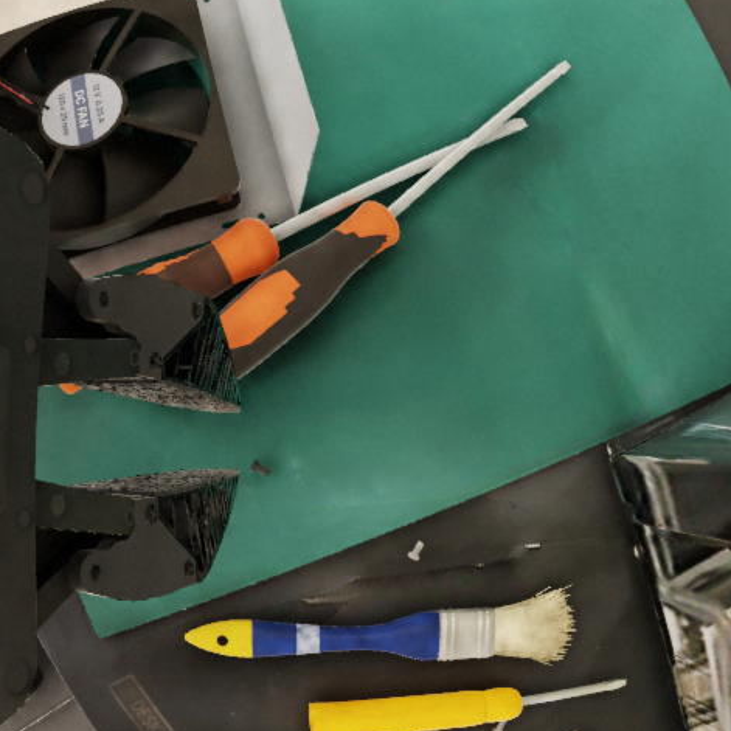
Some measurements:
Between the grey metal cover at pixel column 249, row 97 and the yellow handled screwdriver at pixel column 373, row 719, what's the distance? [cm]
29.4 cm
Estimate the distance between the camera and the blue handled brush at pixel column 539, row 624. [cm]
27.0 cm
What is the direct line distance between the blue handled brush at pixel column 539, row 624 and the surface at column 396, row 182? [cm]
22.0 cm
At what distance from the camera does the grey metal cover at pixel column 249, row 97 appear? [cm]
27.8 cm
What's the depth of the surface at column 453, row 227 in this frame? [cm]
29.2 cm
How far does the camera sit from the yellow handled screwdriver at pixel column 373, row 719? [cm]
24.3 cm
Report the depth difference of the surface at column 396, row 182 with respect to the surface at column 304, row 124. [cm]
7.1 cm
The surface at column 304, row 124 and the surface at column 287, row 550: distance? [cm]
17.4 cm
